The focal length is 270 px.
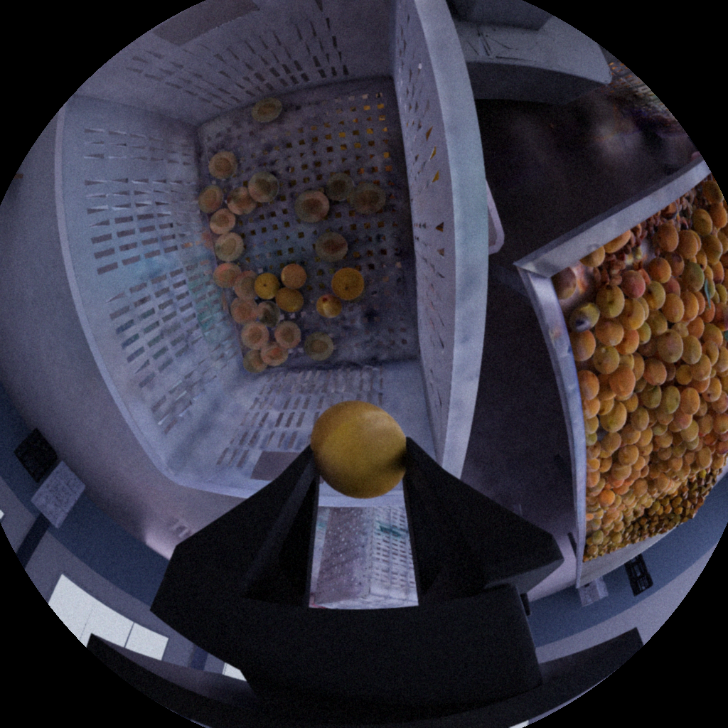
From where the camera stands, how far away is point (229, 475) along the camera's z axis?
0.896 ft

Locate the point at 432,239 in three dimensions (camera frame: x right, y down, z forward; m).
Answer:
(0.053, -0.096, 0.192)

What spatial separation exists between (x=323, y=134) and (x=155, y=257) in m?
0.287

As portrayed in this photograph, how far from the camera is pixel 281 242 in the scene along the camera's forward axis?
379mm

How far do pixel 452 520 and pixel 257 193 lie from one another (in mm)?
432

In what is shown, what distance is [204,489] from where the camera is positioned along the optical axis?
0.270 metres

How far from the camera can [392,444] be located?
0.308 feet

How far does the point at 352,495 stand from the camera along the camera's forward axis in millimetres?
96

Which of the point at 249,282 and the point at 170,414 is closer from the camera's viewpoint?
the point at 170,414

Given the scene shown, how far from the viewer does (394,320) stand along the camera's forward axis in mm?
432

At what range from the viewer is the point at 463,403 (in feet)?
0.578

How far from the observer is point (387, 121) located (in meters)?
0.279

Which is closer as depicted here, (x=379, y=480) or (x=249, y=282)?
(x=379, y=480)

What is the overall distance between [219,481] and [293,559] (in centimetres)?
24.1

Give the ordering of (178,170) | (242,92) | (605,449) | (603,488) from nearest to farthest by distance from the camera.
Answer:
1. (242,92)
2. (178,170)
3. (605,449)
4. (603,488)

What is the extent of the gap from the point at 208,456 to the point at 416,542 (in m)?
0.318

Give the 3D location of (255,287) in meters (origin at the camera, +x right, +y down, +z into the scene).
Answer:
(-0.166, -0.117, 0.385)
